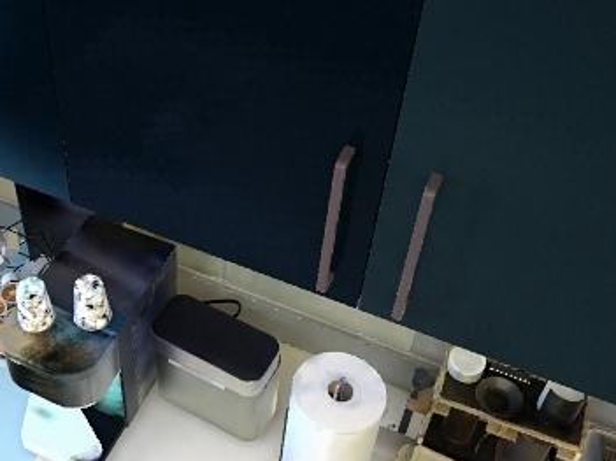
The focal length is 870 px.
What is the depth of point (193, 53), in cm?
100.9
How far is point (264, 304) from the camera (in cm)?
180.5
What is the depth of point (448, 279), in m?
1.057
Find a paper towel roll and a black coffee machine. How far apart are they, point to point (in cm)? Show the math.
Paper towel roll: pixel (329, 458), depth ≈ 141.5 cm
Black coffee machine: pixel (106, 358), depth ≈ 147.0 cm
Difference across the image ≈ 39.6 cm
Depth difference = 147.0 − 141.5 = 5.5 cm
Total distance = √(difference across the image² + depth difference²) = √(39.6² + 5.5²) = 40.0 cm
